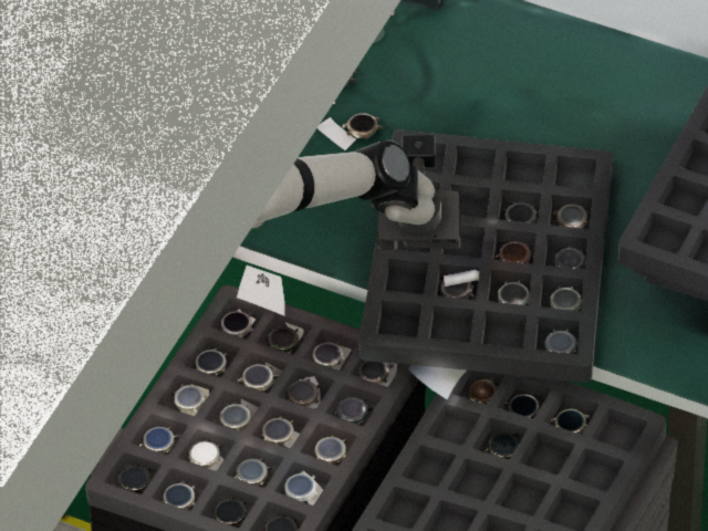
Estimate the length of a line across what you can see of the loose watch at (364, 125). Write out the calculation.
Actual size ≈ 4.9 cm
Endpoints: (346, 123), (381, 128)
Size in pixels = √((381 - 346)² + (128 - 123)²) = 35 px
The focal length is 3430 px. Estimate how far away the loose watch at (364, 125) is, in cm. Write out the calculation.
Distance from the camera = focal length × actual size / size in pixels = 3430 × 4.9 / 35 = 480.2 cm
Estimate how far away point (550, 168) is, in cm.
456.7
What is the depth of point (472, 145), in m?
4.60
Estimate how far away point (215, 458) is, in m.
4.42
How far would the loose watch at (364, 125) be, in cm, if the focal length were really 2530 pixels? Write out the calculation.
Distance from the camera = focal length × actual size / size in pixels = 2530 × 4.9 / 35 = 354.2 cm
